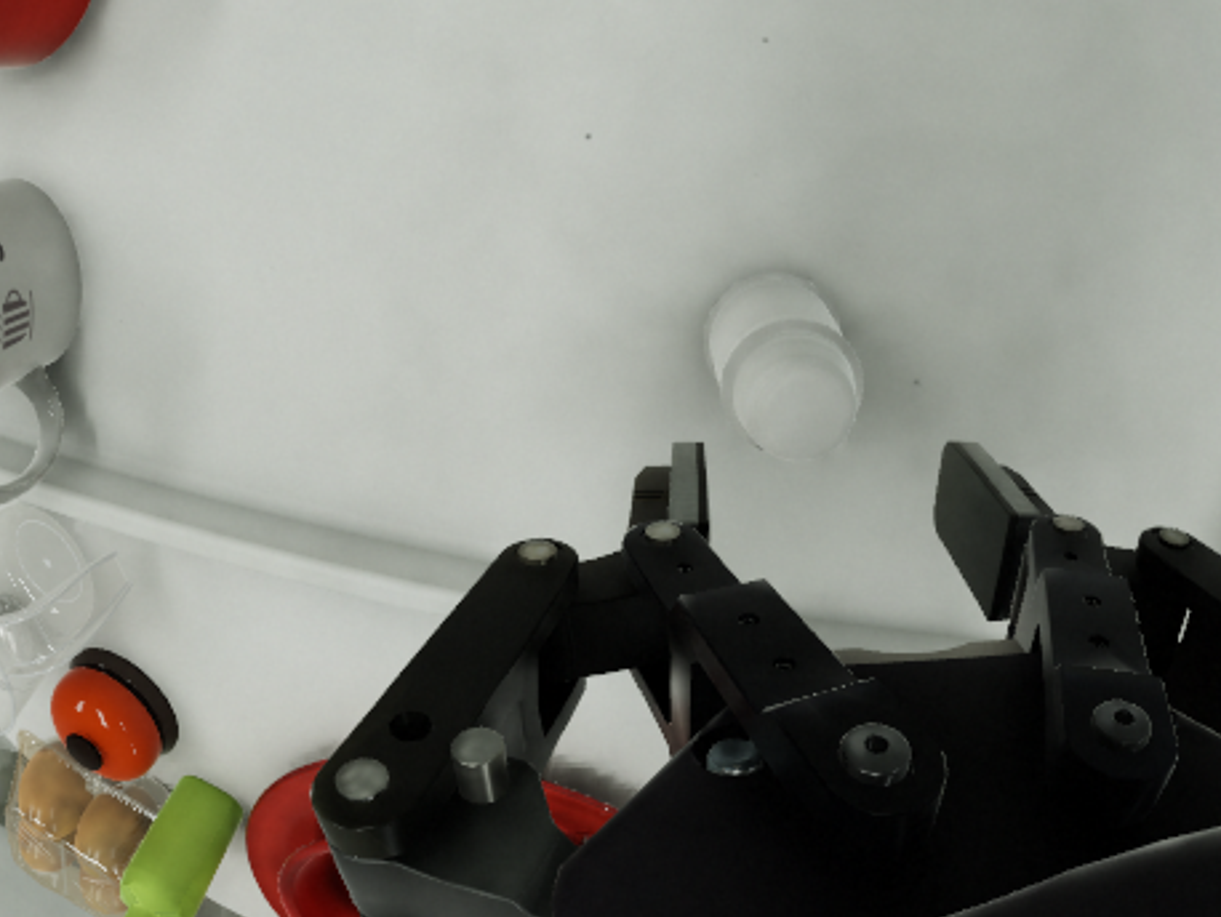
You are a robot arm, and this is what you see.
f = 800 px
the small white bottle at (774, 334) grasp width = 3.7 cm.
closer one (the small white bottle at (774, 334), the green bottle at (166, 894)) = The small white bottle.
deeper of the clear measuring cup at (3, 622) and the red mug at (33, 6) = The clear measuring cup.
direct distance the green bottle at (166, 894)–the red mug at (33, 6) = 38.0 cm.
